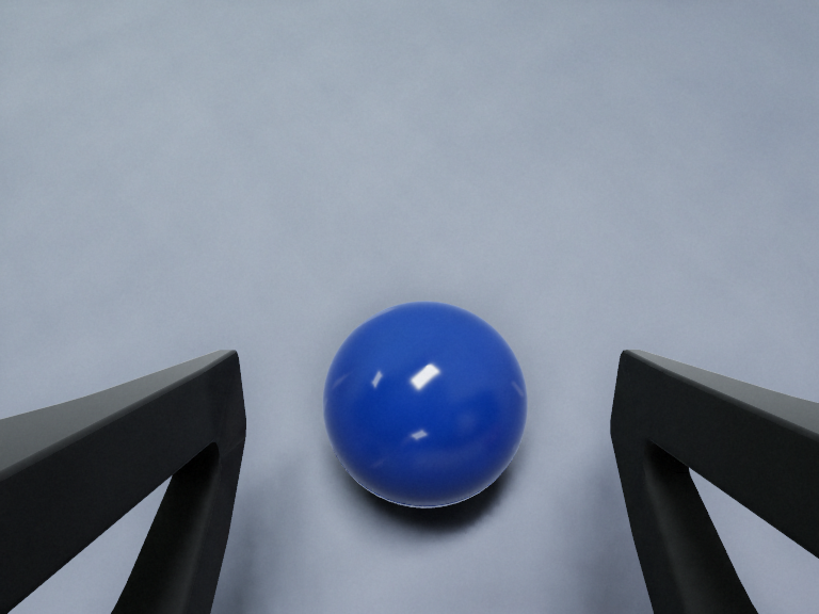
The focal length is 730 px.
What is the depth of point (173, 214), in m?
0.160
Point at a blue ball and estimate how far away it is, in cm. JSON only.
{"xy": [444, 371], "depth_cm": 10.7}
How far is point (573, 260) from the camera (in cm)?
15.5
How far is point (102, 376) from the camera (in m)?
0.144
